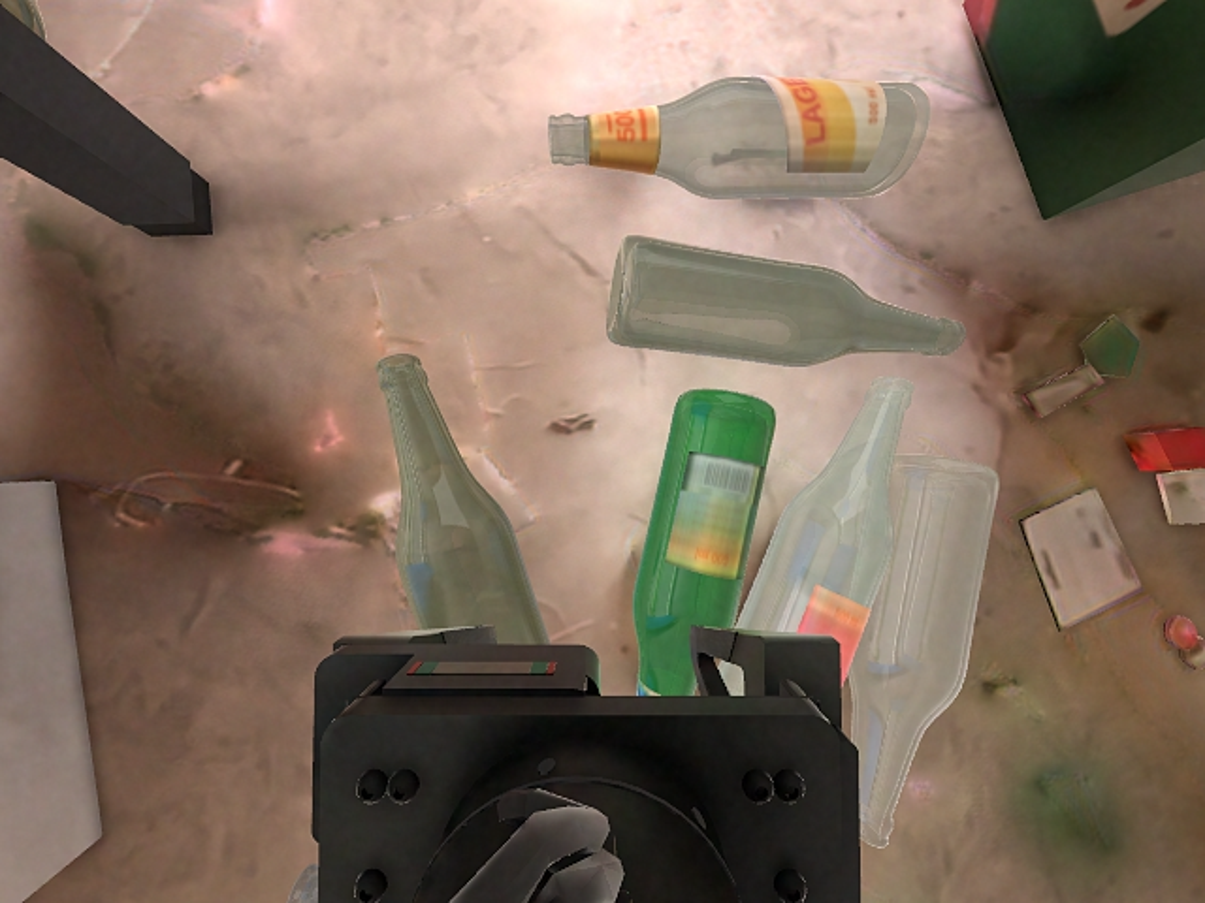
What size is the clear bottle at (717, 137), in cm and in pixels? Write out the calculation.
Real size ≈ 27.2 cm
Opposite edges: (548, 137), (925, 137)
Size in pixels = 925 − 548 = 377 px
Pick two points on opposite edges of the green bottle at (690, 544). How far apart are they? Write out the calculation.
Real size ≈ 6.7 cm
Opposite edges: (646, 535), (749, 556)
Size in pixels = √((749 − 646)² + (556 − 535)²) = 105 px
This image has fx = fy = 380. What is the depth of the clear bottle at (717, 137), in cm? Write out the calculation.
Distance from the camera = focal length × real size / size in pixels = 380 × 27.2 / 377 = 27.4 cm
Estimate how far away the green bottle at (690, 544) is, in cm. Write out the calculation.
Distance from the camera = focal length × real size / size in pixels = 380 × 6.7 / 105 = 24.2 cm
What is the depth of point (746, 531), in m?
0.240
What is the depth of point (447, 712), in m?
0.076
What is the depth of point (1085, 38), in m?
0.304
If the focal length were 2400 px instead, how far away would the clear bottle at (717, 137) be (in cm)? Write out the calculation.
Distance from the camera = focal length × real size / size in pixels = 2400 × 27.2 / 377 = 173.2 cm
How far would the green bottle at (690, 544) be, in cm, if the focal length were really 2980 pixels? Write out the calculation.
Distance from the camera = focal length × real size / size in pixels = 2980 × 6.7 / 105 = 190.2 cm
